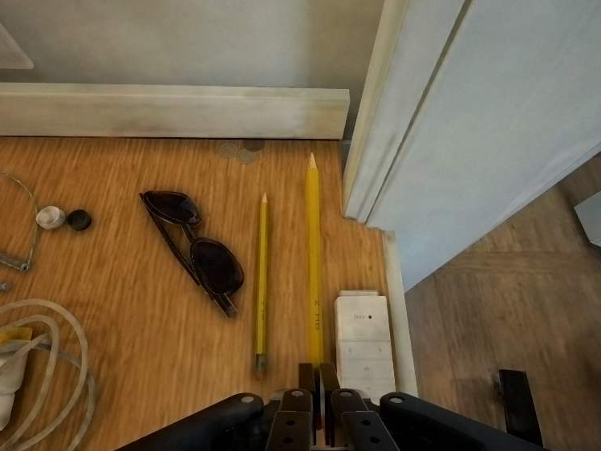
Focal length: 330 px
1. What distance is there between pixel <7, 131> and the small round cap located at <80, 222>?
Just about 5.9 inches.
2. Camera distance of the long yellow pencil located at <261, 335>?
The depth is 10.8 inches.
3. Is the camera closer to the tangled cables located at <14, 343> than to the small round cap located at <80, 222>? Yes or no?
Yes.
